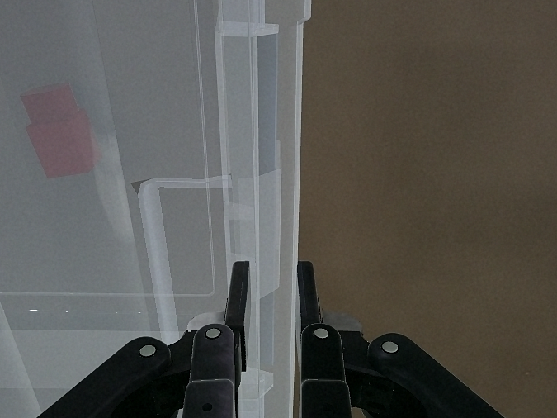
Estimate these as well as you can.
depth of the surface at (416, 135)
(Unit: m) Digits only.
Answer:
0.362
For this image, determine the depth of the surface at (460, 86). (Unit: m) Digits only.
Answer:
0.345
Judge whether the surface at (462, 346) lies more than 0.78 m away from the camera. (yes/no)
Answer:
No.
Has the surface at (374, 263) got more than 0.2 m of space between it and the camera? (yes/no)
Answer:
Yes.
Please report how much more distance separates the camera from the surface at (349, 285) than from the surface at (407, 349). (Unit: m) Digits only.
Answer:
0.295
